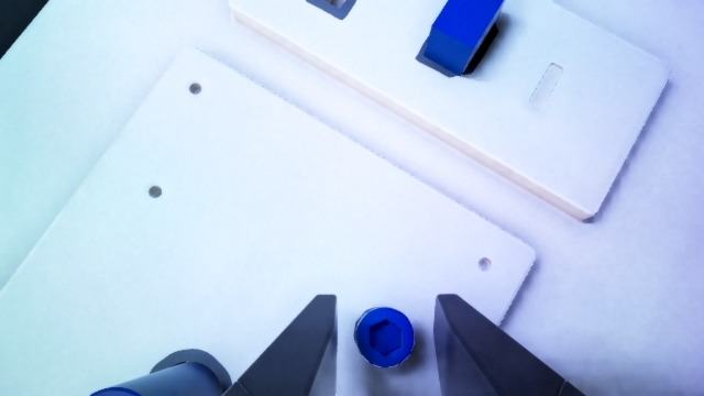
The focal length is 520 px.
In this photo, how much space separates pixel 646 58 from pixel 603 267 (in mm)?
59

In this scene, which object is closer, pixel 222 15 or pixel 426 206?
pixel 426 206

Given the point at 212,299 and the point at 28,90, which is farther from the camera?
the point at 28,90

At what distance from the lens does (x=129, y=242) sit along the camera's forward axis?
0.134m

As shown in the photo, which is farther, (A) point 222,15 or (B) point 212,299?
(A) point 222,15

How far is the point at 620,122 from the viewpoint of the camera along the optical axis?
14.1 cm

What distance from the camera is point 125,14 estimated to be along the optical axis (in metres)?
0.157

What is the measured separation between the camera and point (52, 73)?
154 millimetres

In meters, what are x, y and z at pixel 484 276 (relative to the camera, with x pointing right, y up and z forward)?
(0.034, -0.020, 0.133)

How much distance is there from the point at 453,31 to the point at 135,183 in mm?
90

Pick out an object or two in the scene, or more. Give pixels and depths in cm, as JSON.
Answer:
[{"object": "blue rectangular plug", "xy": [464, 34], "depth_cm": 12.9}]

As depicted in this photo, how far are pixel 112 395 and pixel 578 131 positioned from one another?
125 mm

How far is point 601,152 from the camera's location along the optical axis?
0.458 feet

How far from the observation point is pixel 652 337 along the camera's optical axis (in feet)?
0.453

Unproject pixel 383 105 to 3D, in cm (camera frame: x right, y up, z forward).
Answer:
(0.9, 2.6, 14.9)

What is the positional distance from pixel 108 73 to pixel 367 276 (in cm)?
9.7

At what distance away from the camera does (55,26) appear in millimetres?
157

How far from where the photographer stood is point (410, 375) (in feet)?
0.419
